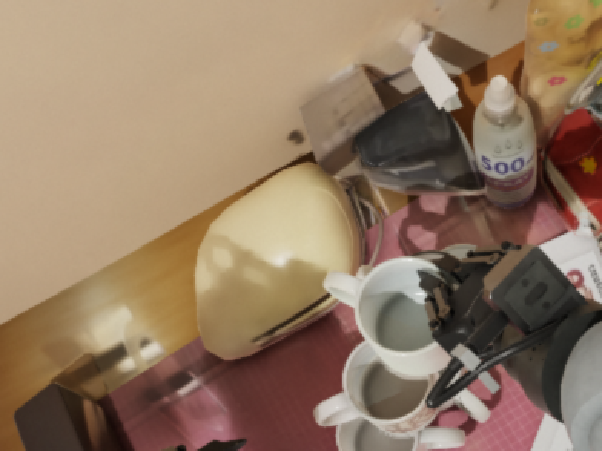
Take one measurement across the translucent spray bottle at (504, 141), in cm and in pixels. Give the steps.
Real span ≈ 6.1 cm
Edges: (473, 144), (535, 139)
Span in pixels = √((535 − 473)² + (144 − 139)²) = 62 px
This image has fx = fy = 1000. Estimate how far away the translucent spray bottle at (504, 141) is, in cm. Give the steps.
Depth = focal length × real span / span in pixels = 1000 × 6.1 / 62 = 98.4 cm
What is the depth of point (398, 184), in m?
1.112
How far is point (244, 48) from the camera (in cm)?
99.6
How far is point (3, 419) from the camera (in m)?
1.196
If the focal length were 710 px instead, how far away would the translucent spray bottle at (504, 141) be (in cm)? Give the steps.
Depth = focal length × real span / span in pixels = 710 × 6.1 / 62 = 69.9 cm
